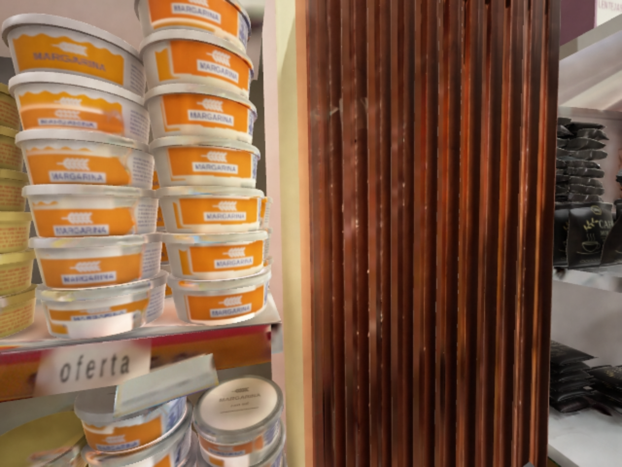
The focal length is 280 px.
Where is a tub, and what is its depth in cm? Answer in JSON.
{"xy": [205, 155], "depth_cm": 27.9}
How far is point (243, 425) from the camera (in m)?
0.334
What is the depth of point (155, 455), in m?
0.305
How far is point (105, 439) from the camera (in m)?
0.291
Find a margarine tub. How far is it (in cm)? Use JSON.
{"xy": [229, 433], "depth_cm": 32.2}
